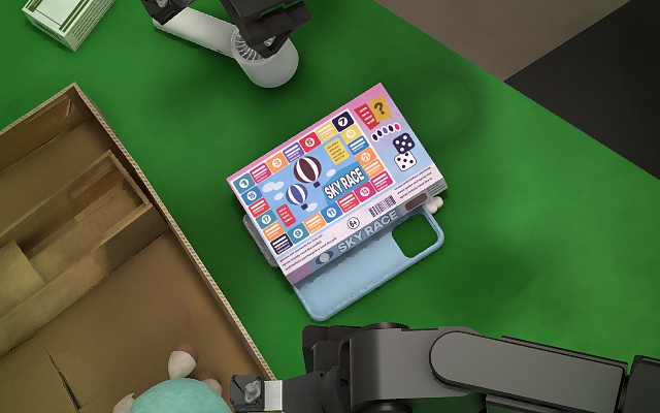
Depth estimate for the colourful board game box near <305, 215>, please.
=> 2.23 m
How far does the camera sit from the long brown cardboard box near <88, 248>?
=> 2.28 m
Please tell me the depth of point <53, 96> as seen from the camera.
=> 2.30 m
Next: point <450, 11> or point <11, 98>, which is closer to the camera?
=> point <11, 98>
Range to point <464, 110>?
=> 2.29 m
